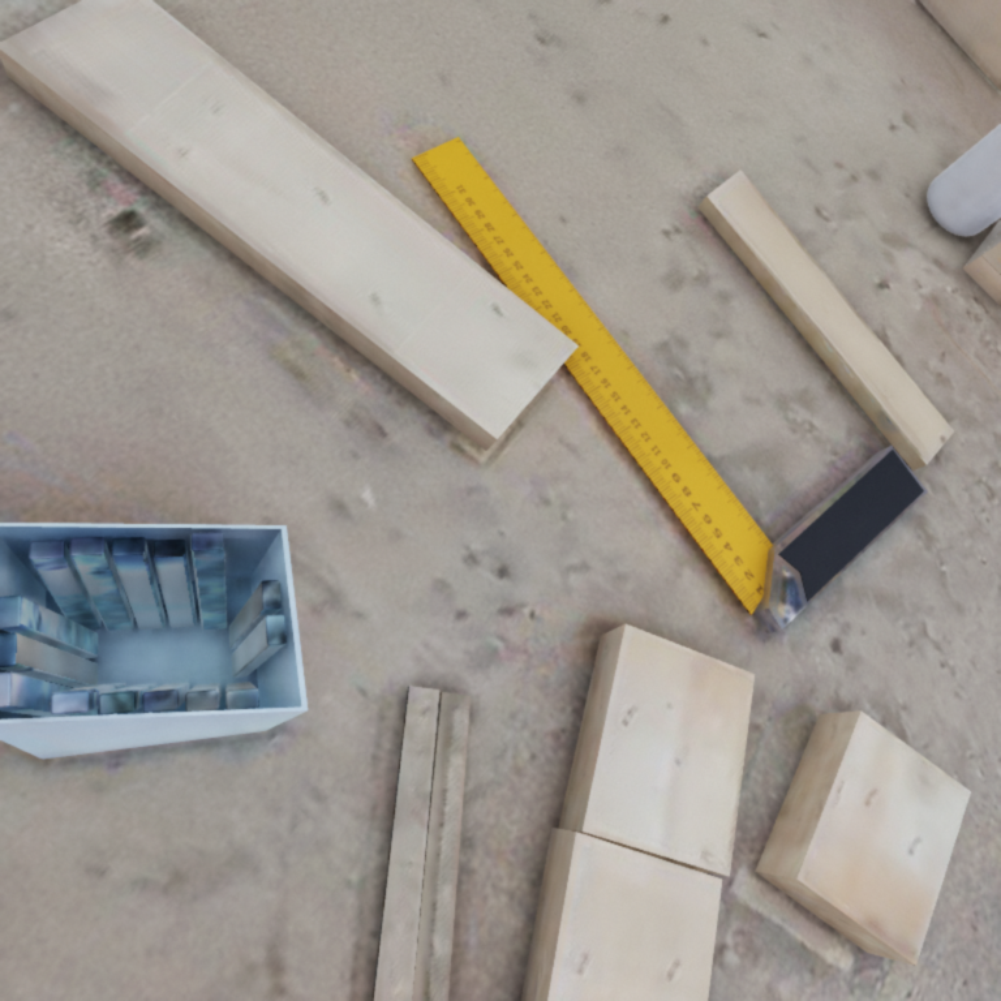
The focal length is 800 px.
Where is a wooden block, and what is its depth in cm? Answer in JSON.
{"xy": [888, 870], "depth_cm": 40.8}
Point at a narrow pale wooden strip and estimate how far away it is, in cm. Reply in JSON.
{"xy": [738, 200], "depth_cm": 55.0}
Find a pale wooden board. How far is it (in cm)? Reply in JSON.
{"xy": [432, 296], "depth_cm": 43.8}
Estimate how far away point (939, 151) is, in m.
0.657
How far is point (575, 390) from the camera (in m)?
0.480
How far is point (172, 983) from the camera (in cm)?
32.9
